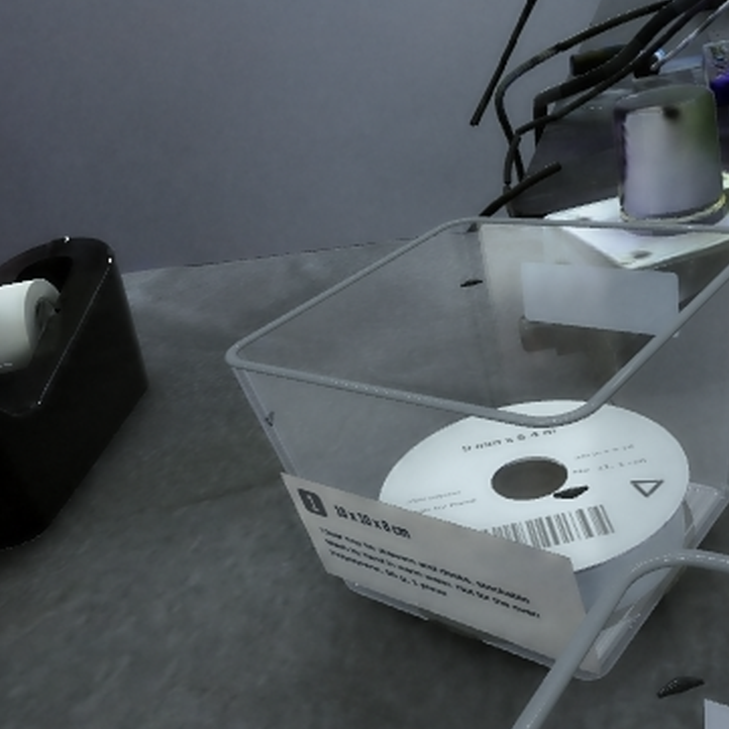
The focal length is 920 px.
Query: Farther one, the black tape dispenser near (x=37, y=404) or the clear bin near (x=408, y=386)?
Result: The black tape dispenser
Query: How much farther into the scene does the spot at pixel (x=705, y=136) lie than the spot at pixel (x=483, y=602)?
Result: About 9.0 cm
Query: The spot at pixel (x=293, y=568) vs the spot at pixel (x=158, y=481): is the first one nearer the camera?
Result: Yes
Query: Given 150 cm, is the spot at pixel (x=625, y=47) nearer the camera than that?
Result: Yes
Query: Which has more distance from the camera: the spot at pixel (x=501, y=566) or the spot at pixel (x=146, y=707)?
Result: The spot at pixel (x=146, y=707)
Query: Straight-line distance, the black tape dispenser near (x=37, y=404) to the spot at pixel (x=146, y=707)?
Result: About 13.0 cm
